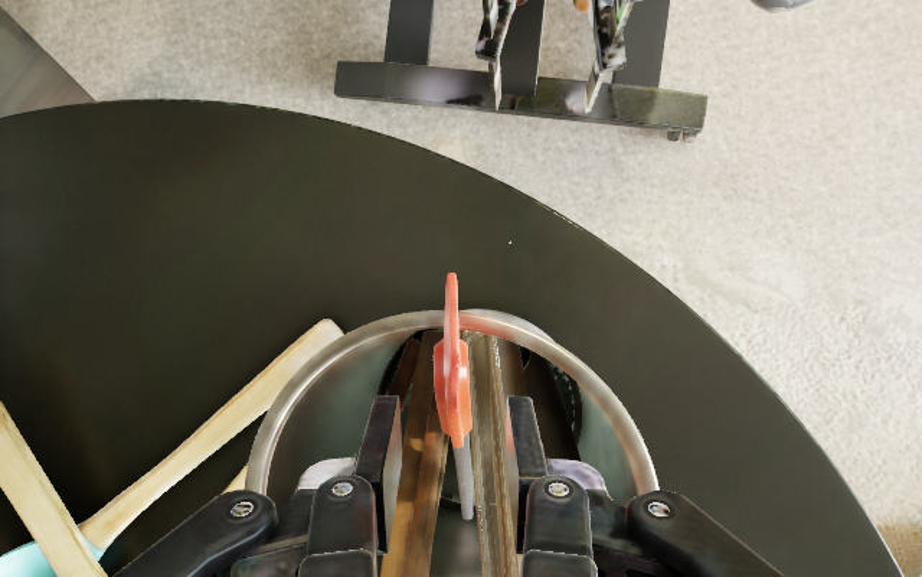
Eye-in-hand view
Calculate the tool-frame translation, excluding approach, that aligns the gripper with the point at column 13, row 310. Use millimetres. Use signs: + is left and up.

(299, -48)

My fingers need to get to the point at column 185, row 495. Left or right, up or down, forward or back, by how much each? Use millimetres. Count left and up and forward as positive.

(179, -160, 170)

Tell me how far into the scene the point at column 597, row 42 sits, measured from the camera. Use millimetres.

441

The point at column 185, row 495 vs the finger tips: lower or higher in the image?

lower

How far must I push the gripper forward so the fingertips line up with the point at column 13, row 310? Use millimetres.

217

